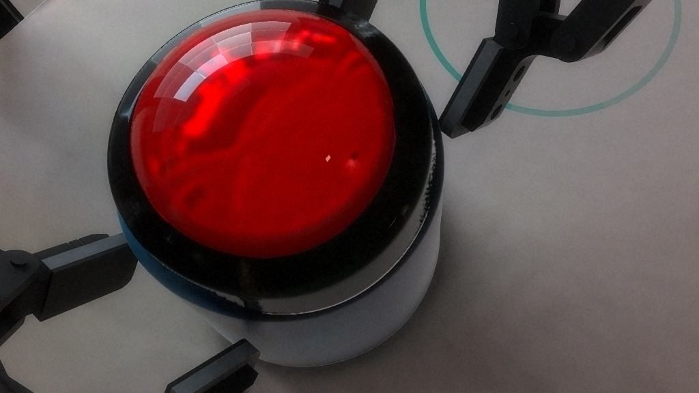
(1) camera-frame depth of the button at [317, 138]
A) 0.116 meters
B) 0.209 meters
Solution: B)
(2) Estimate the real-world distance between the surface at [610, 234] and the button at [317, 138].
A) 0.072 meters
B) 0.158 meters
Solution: B)
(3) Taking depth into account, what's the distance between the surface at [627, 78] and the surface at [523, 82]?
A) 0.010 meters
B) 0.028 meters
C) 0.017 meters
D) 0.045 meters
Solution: D)
